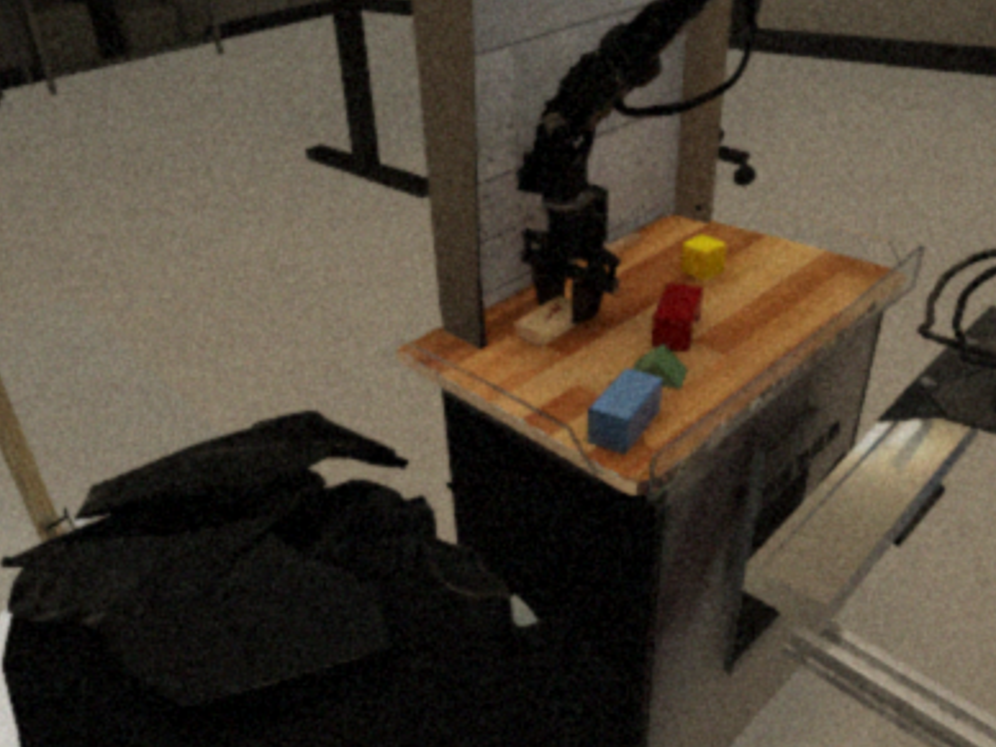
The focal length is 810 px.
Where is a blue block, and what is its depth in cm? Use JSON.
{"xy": [632, 414], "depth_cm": 54.7}
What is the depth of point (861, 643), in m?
0.40
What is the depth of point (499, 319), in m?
0.73
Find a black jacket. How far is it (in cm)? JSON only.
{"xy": [358, 645], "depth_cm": 40.6}
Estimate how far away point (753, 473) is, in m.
0.68
